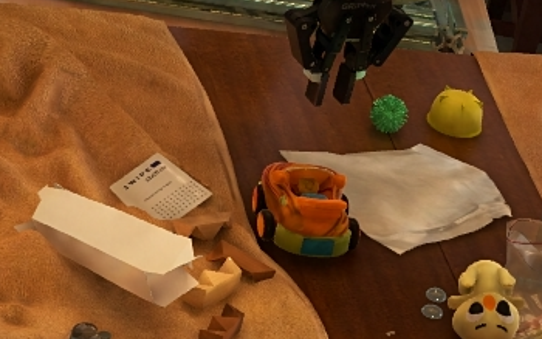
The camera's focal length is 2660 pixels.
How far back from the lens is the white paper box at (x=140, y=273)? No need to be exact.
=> 231 cm
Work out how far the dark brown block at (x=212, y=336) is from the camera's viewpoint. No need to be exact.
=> 233 cm
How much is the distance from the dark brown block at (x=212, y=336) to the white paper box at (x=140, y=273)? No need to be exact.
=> 9 cm
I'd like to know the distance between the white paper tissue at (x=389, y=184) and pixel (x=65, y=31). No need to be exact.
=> 40 cm
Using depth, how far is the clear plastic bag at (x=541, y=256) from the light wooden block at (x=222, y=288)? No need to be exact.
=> 32 cm
